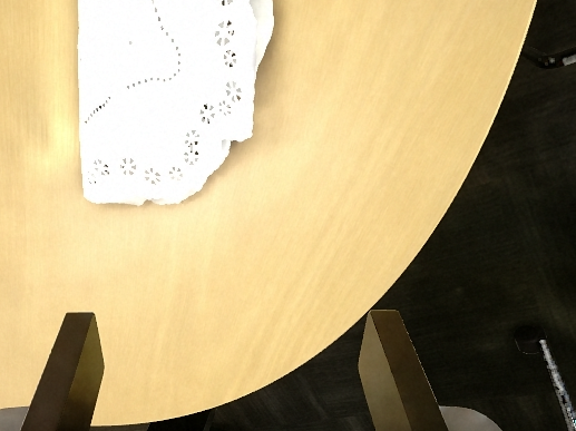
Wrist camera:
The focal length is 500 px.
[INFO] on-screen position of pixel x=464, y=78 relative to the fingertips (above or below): Above
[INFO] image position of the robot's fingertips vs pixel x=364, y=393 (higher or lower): Higher
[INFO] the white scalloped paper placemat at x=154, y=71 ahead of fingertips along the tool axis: 19cm
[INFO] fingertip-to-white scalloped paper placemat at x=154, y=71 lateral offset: Left 4cm
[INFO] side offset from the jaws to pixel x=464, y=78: Right 12cm
